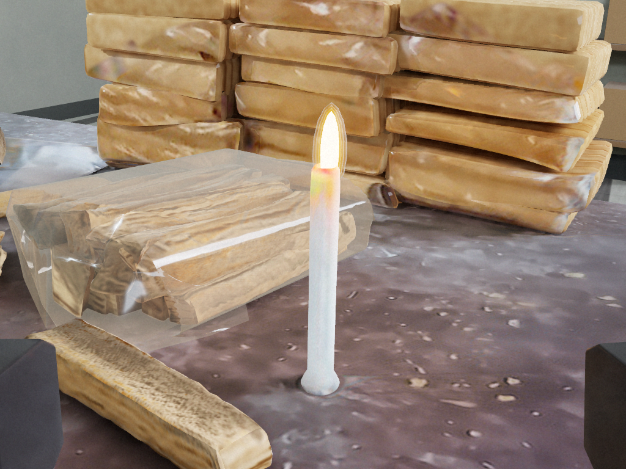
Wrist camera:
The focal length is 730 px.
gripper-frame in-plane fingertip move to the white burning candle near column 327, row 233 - Right 1 centimeter / down 2 centimeters.
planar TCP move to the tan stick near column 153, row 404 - Left 9 centimeters / down 11 centimeters.
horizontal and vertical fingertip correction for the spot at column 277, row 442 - Left 2 centimeters / down 13 centimeters.
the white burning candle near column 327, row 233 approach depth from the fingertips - 31 centimeters.
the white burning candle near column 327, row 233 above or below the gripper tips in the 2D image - Above.
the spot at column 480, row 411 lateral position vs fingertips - Right 10 centimeters.
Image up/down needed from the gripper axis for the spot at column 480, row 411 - Down.
